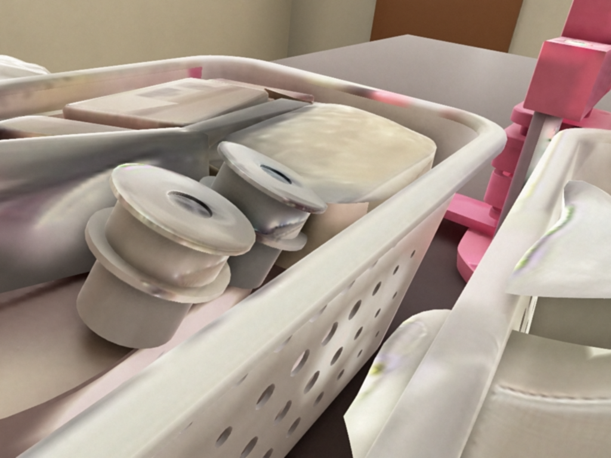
Estimate the distance between the camera and the off-white flanged cylinder seen at column 184, row 262. Use centimeters. Answer in a sentence.
Answer: In this image, the depth of the off-white flanged cylinder seen at column 184, row 262 is roughly 12.5 cm.
Check whether the distance from the camera to the spot at pixel column 149, row 275 is below 6.2 cm. Return a boolean.
Answer: False
Pick the nearer of the spot at pixel column 100, row 151 and the spot at pixel column 588, row 83. Answer in a sentence.
Answer: Between the spot at pixel column 100, row 151 and the spot at pixel column 588, row 83, the one that comes first in depth is the spot at pixel column 100, row 151.
Is the spot at pixel column 207, row 400 nearer to the point the photo was taken from than the spot at pixel column 181, row 455? Return a boolean.
Answer: True
